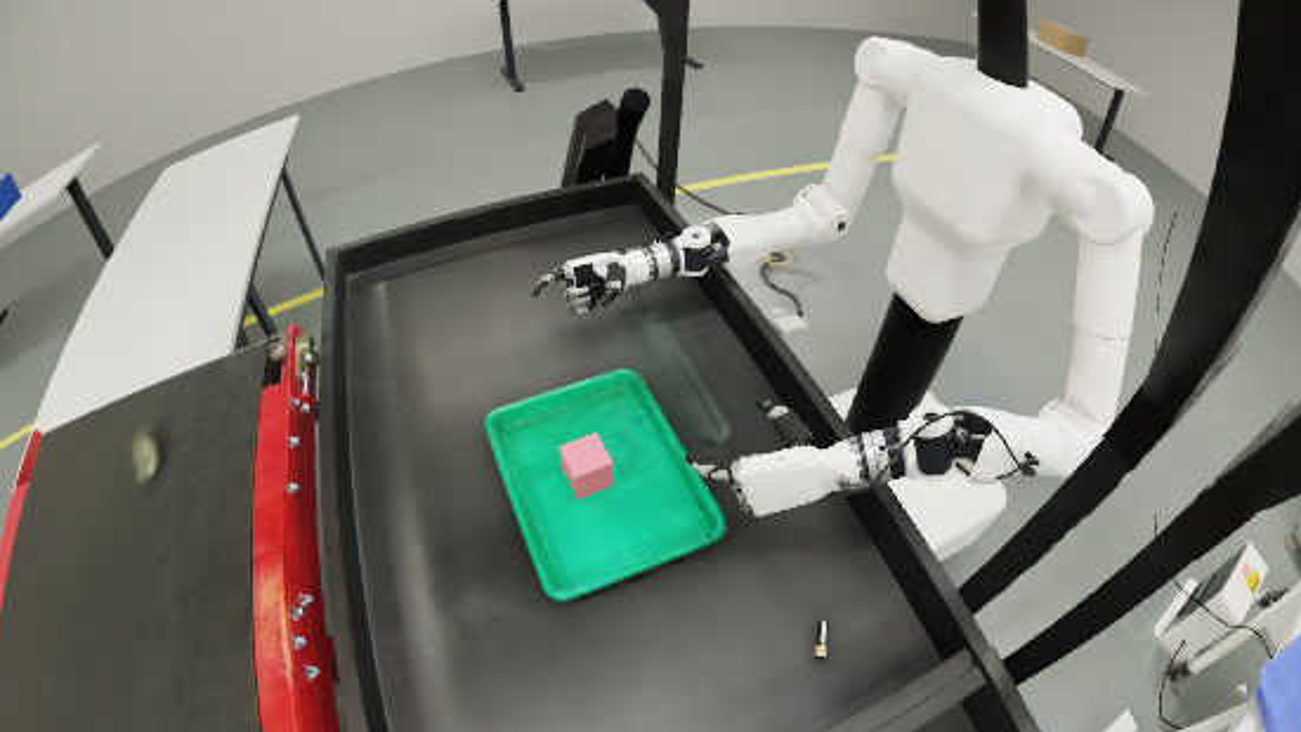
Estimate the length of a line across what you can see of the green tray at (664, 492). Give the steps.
Actual span ~ 26.3 cm
Opposite edges: (514, 511), (684, 446)
Apparent span = sqrt((684 - 514)**2 + (511 - 446)**2) = 182 px
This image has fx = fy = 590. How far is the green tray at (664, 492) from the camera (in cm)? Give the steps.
Depth = focal length * actual span / apparent span = 590 * 26.3 / 182 = 85.3 cm
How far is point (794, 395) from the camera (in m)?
0.897
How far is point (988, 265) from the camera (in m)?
0.730
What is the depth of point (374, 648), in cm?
69.9
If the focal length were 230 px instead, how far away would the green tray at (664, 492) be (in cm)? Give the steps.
Depth = focal length * actual span / apparent span = 230 * 26.3 / 182 = 33.2 cm
